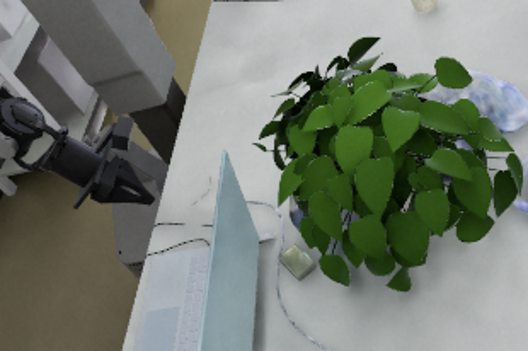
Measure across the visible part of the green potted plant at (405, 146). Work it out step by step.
Real size ≈ 32.8 cm
Edge pixels: (301, 218), (471, 102)
Size in pixels = √((471 - 301)² + (218 - 102)²) = 206 px
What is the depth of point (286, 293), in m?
1.095
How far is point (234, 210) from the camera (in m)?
1.011
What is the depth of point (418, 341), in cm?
94.2
